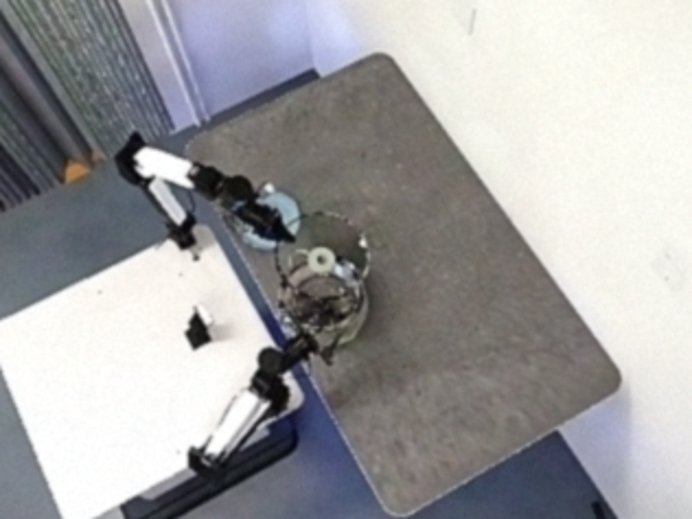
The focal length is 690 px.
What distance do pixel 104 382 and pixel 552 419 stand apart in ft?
4.16

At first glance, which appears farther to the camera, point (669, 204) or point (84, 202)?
point (84, 202)

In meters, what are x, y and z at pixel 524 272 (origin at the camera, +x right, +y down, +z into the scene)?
(0.532, 0.054, 2.052)

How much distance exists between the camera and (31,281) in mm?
2965

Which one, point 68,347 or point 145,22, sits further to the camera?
point 145,22

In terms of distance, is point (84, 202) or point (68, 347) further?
point (84, 202)

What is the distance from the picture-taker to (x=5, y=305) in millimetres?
2920

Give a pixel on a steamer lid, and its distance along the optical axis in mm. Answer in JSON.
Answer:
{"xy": [329, 248], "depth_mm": 1766}

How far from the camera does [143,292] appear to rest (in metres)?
2.08

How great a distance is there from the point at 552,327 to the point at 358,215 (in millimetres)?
677

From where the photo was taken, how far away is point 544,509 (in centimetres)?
243.5

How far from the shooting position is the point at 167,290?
6.816 feet

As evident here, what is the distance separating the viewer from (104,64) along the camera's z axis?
277.5 cm

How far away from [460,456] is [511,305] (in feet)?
1.55

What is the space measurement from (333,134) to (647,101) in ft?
3.72

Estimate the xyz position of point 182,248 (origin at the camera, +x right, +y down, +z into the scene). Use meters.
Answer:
(-0.494, -0.016, 2.127)

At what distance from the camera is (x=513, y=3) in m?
1.63

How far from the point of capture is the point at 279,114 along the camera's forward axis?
7.710ft
